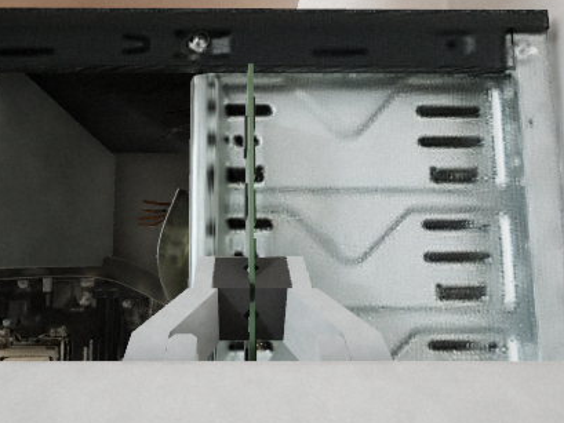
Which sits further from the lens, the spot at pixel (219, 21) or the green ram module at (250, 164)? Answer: the spot at pixel (219, 21)
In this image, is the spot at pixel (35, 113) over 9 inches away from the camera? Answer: no
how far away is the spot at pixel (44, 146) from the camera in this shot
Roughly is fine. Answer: 7 inches
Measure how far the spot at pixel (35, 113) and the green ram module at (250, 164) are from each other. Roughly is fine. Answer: 5 inches
